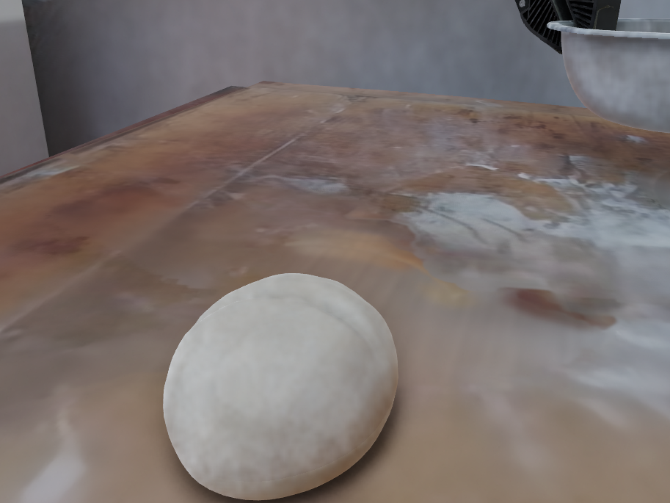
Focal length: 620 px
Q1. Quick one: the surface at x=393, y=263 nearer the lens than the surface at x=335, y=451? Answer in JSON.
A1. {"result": false}

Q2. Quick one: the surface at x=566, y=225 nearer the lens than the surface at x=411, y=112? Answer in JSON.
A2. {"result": true}

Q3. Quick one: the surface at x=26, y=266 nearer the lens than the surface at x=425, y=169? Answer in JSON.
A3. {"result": true}

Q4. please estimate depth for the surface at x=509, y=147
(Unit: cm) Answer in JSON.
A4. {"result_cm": 39.9}

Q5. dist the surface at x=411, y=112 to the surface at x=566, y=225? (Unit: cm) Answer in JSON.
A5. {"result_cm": 22.5}

